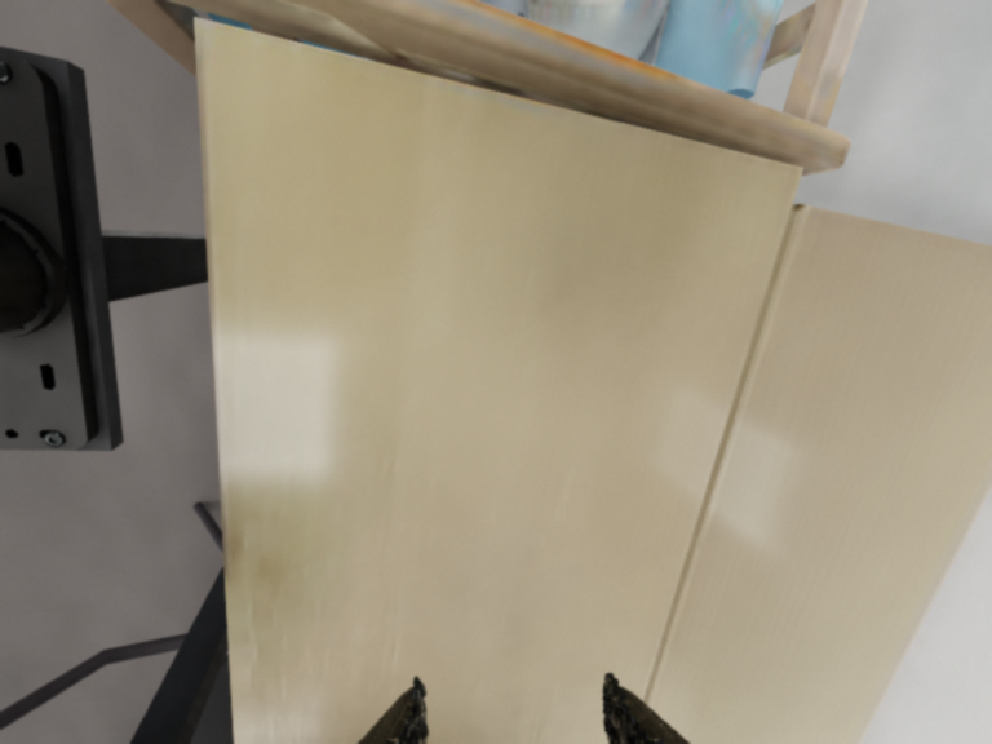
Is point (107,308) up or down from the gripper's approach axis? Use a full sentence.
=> In the gripper frame, the vertical direction toward point (107,308) is up.
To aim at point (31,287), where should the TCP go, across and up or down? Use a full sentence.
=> In the plane at right angles to the fingers, the tool must move to align with point (31,287) by 23.2 cm to the left and 13.2 cm up.
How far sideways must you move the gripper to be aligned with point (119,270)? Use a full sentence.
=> The left/right displacement of point (119,270) relative to the tool tip is 26.2 cm to the left.
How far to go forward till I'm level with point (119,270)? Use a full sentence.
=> In the pointing direction, the distance still to close between the jaws and point (119,270) is 17.0 cm.
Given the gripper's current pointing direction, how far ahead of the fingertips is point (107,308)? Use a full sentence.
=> Along where the gripper points, the separation between its tips and point (107,308) is 13.1 cm.
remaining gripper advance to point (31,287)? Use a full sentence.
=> The along-axis distance from the fingertips to point (31,287) works out to 8.9 cm.
